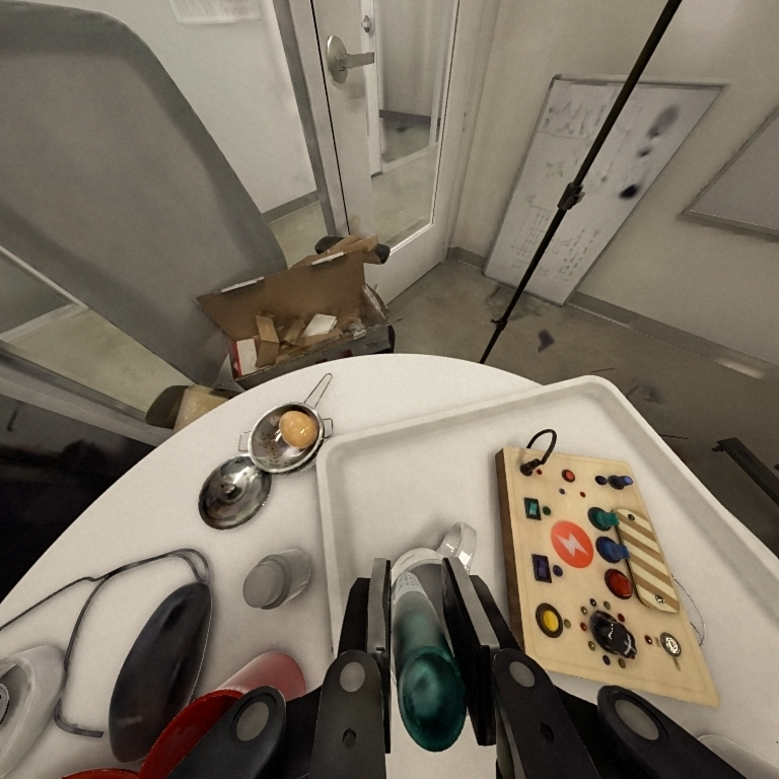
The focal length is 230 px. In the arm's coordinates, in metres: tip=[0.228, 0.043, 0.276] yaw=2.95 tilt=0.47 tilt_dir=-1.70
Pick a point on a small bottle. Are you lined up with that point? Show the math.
Small bottle: pixel (282, 577)
Where the gripper would land: (403, 543)
Offset right in the picture ≈ -0.116 m
Offset up in the picture ≈ -0.023 m
Picture right, in the arm's axes = (cos(yaw), sin(yaw)) = (cos(2.95), sin(2.95)) = (-0.982, 0.190)
Picture up, in the arm's axes = (-sin(yaw), cos(yaw)) = (-0.190, -0.982)
Move = offset right * picture right + offset up * picture up = -0.116 * (-0.982, 0.190) + (-0.023) * (-0.190, -0.982) = (0.118, 0.001) m
New position = tip + move = (0.228, 0.043) + (0.118, 0.001) = (0.346, 0.044) m
Distance to move = sqrt(0.118^2 + 0.001^2) = 0.118 m
Lined up (within 0.02 m)? 0.118 >= 0.02, so no
